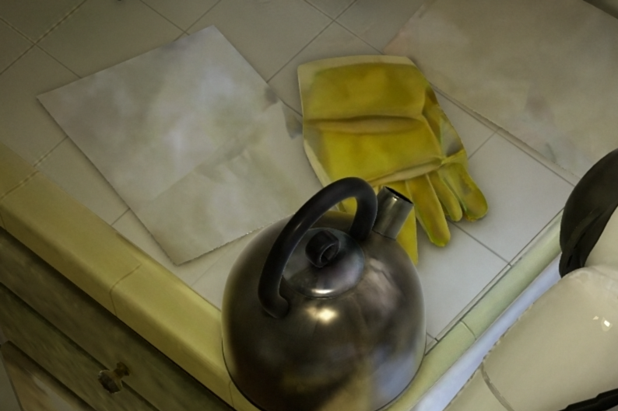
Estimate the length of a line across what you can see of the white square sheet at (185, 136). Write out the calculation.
True size ~ 19.3 cm
Edge pixels: (118, 193), (260, 76)
Size in the image = sqrt((260 - 118)**2 + (193 - 76)**2) = 184 px
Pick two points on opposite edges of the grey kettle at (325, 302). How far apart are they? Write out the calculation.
True size ~ 18.6 cm
Edge pixels: (221, 306), (424, 299)
Size in the image = sqrt((424 - 221)**2 + (306 - 299)**2) = 203 px
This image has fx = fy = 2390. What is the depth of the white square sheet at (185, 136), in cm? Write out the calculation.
Distance from the camera = focal length * true size / size in the image = 2390 * 19.3 / 184 = 250.7 cm
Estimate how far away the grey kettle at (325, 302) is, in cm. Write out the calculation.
Distance from the camera = focal length * true size / size in the image = 2390 * 18.6 / 203 = 219.0 cm
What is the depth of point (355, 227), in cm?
216.5
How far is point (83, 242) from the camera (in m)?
2.327
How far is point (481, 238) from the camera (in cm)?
232.1
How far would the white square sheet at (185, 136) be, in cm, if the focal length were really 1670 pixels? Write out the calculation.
Distance from the camera = focal length * true size / size in the image = 1670 * 19.3 / 184 = 175.2 cm
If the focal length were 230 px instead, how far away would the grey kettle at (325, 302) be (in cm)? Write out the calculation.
Distance from the camera = focal length * true size / size in the image = 230 * 18.6 / 203 = 21.1 cm
